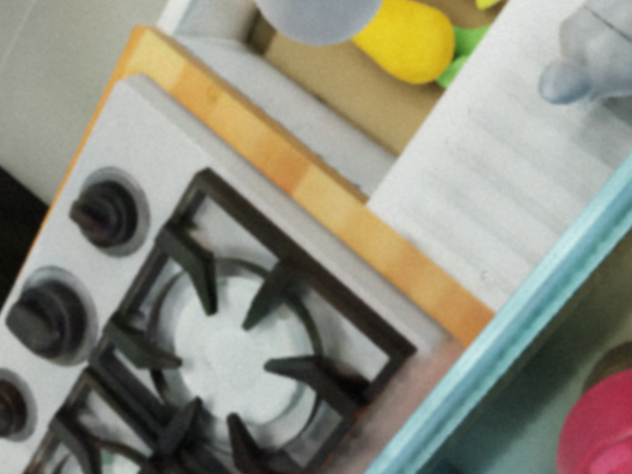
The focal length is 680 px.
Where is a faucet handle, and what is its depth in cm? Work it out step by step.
Pixel: (599, 65)
Endpoints: (565, 107), (620, 34)
Apparent size = sqrt((620 - 565)^2 + (107 - 34)^2) = 91 px
Physical size ≈ 3.0 cm
Distance = focal length * physical size / apparent size = 680 * 3.0 / 91 = 22.4 cm
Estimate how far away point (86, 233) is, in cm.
36.5
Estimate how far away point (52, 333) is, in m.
0.379
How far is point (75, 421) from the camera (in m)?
0.386
